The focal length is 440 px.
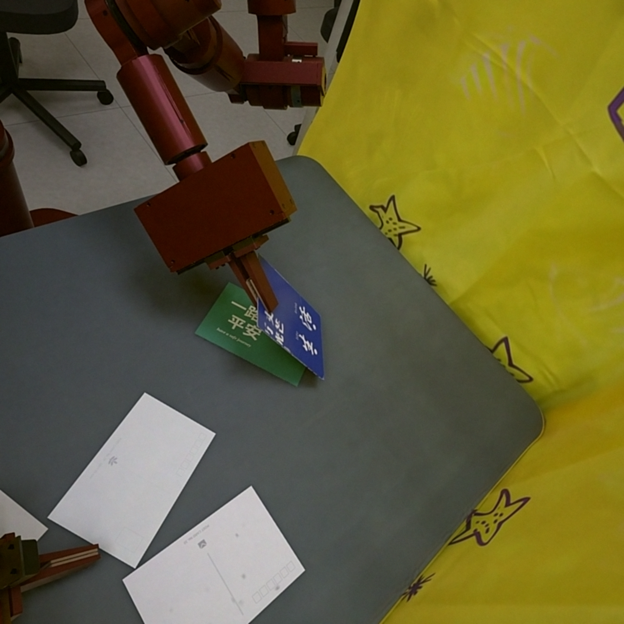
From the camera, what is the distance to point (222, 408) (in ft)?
1.661

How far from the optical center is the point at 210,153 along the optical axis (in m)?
1.785

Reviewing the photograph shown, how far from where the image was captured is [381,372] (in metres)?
0.597

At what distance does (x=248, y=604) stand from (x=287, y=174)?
609 millimetres

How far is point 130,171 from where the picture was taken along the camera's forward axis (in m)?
1.610

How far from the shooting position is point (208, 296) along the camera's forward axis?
1.895 feet

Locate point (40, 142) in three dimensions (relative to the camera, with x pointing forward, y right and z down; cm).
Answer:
(155.6, -96.4, -60.1)

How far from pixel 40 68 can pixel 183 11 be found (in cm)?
182.7

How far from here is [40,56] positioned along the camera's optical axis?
178.0 cm

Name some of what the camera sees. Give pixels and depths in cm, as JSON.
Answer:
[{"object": "white postcard", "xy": [148, 435], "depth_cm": 46.6}]

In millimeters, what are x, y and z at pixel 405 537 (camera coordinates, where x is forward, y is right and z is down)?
(493, 106, 254)

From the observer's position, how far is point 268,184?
395 millimetres

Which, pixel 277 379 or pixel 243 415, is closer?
pixel 243 415

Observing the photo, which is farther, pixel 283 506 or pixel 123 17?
pixel 283 506

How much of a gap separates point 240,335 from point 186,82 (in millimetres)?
1832

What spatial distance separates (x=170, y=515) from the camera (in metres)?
0.436

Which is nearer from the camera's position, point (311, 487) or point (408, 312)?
point (311, 487)

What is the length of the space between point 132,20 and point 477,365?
588 millimetres
